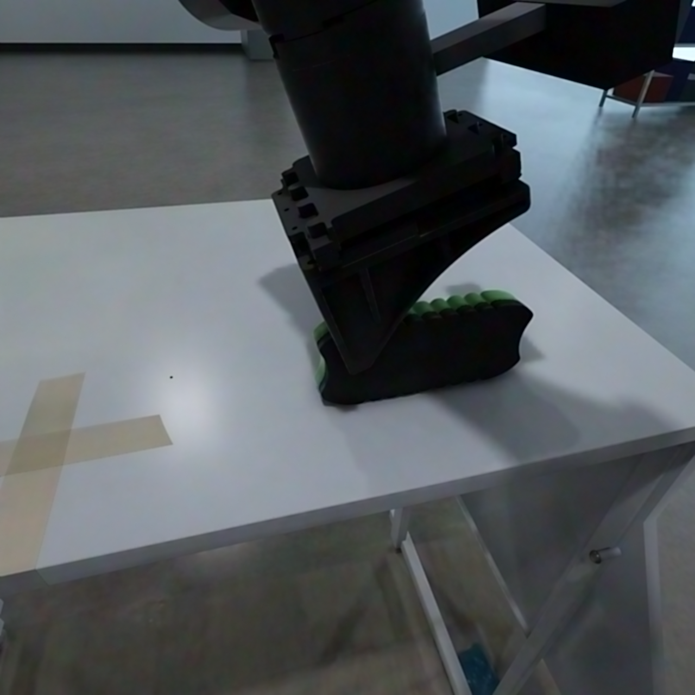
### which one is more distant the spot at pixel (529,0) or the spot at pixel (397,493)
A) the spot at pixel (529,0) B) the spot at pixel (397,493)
B

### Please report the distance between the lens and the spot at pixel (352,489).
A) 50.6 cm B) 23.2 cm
B

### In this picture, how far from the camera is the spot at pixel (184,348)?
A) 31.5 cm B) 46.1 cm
A

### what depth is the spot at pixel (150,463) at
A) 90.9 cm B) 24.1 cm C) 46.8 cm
B

